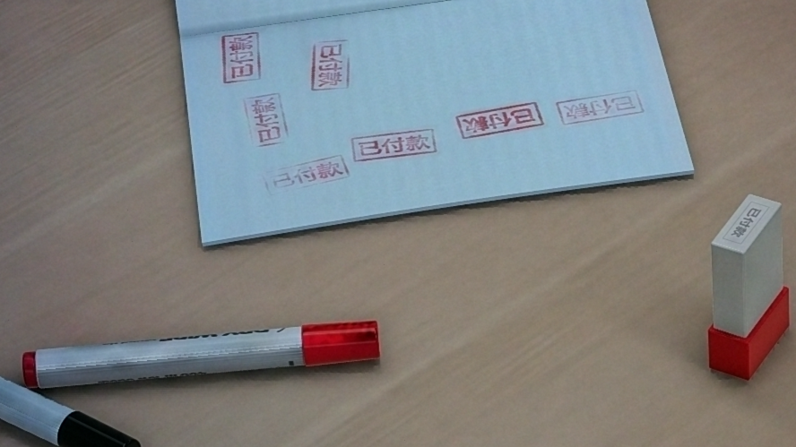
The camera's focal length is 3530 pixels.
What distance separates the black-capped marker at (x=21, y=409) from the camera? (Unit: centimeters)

approx. 142 centimetres

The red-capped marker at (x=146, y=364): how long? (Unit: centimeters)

approx. 11 centimetres

